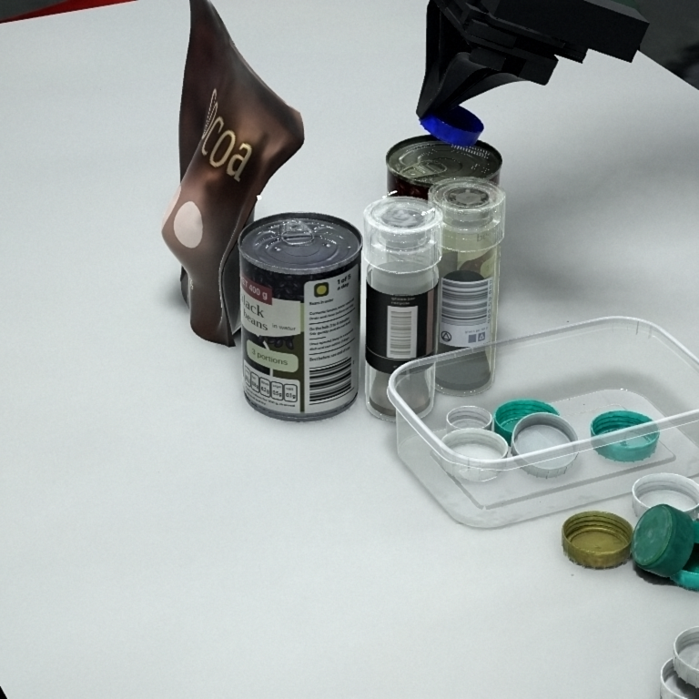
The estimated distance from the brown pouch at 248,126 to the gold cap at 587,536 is thirty-three centimetres.
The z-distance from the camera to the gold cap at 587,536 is one hundred twenty-four centimetres.
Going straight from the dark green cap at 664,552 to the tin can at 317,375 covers twenty-five centimetres.
